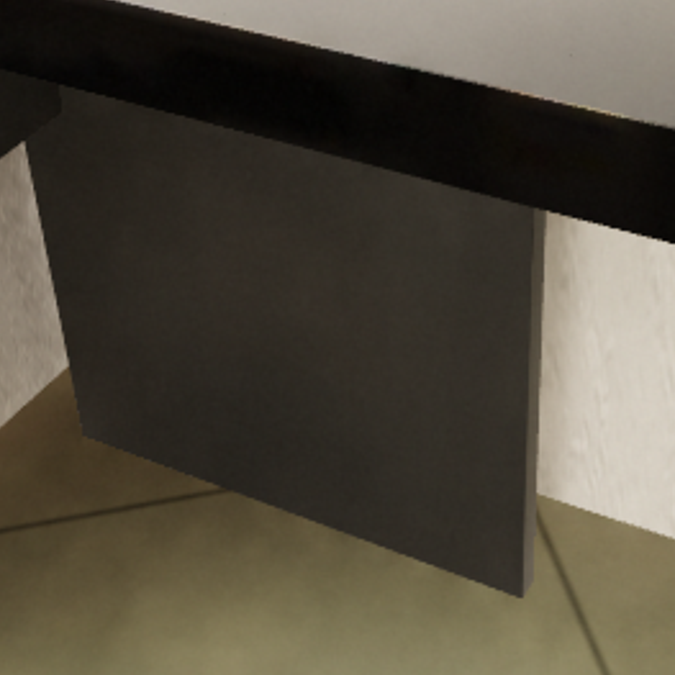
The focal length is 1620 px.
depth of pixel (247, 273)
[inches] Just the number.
37.8
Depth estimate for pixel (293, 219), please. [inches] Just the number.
36.0
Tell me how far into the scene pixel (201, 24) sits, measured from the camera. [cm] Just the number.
33.0
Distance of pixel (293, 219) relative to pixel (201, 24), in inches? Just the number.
23.0
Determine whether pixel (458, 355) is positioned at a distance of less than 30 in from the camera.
No
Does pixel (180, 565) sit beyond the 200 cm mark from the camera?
No
